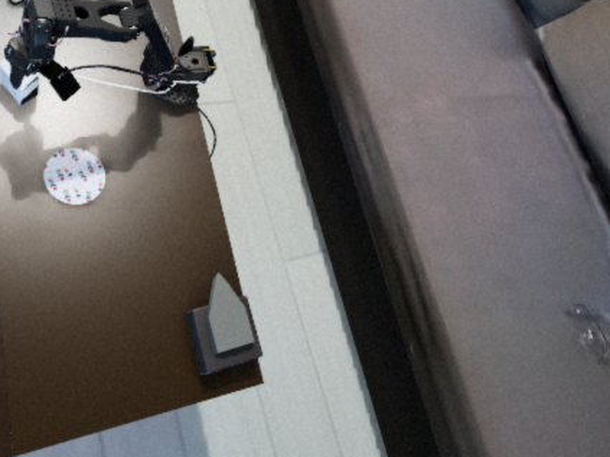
Let me know the depth of the spot at 13,323.
[A] 1.6 metres [B] 0.7 metres [C] 0.4 metres
Answer:
[B] 0.7 metres
Let me know the depth of the spot at 459,82.
[A] 1.4 metres [B] 0.8 metres
Answer:
[A] 1.4 metres
Let me know the depth of the light grey pointed slab at 228,320.
[A] 0.3 metres [B] 1.4 metres [C] 0.5 metres [D] 0.9 metres
Answer:
[D] 0.9 metres
Let me know the depth of the spot at 568,327.
[A] 0.9 metres [B] 0.6 metres [C] 1.3 metres [D] 0.5 metres
Answer:
[C] 1.3 metres
Let me know the depth of the spot at 173,300.
[A] 0.9 metres [B] 0.4 metres [C] 0.2 metres
Answer:
[A] 0.9 metres
Let me know the depth of the spot at 214,46.
[A] 1.5 metres [B] 2.9 metres
Answer:
[A] 1.5 metres
Estimate depth: the spot at 463,178.
[A] 0.7 metres [B] 1.3 metres
Answer:
[B] 1.3 metres
The spot at 463,130 is how far from the camera?
[A] 7.1 metres [B] 1.3 metres [C] 4.0 metres [D] 2.3 metres
Answer:
[B] 1.3 metres
